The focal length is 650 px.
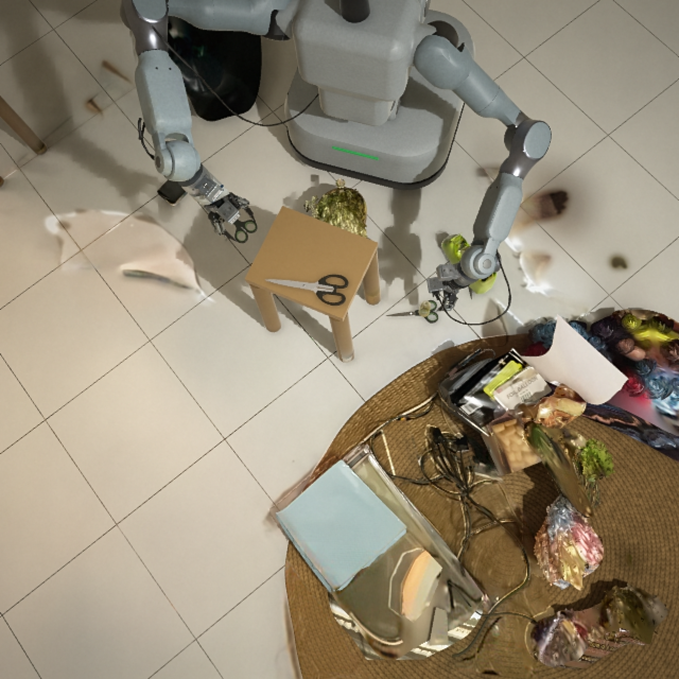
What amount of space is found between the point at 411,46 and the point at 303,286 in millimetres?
661

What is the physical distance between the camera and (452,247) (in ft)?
7.18

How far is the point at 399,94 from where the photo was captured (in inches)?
68.68

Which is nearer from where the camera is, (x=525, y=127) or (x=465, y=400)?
(x=525, y=127)

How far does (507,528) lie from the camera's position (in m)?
2.01

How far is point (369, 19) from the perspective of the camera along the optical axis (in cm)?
159.2

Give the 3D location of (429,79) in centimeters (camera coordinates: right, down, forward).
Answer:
(22.6, -65.7, 165.2)

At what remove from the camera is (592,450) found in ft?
6.11

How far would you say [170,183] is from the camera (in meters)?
2.37

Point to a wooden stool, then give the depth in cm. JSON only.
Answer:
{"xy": [323, 246], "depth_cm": 181.3}

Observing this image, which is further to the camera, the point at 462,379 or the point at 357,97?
the point at 462,379

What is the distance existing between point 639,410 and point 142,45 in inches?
65.91

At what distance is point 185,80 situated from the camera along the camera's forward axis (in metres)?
2.29

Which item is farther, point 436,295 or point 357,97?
point 436,295

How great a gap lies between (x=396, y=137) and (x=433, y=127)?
0.410 feet

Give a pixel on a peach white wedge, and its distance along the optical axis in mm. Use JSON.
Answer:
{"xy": [428, 569], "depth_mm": 1911}

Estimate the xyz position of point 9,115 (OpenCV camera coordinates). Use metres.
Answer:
(-1.117, -0.759, 2.213)

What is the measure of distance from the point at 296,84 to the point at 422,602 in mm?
1681

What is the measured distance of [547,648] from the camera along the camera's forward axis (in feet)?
6.19
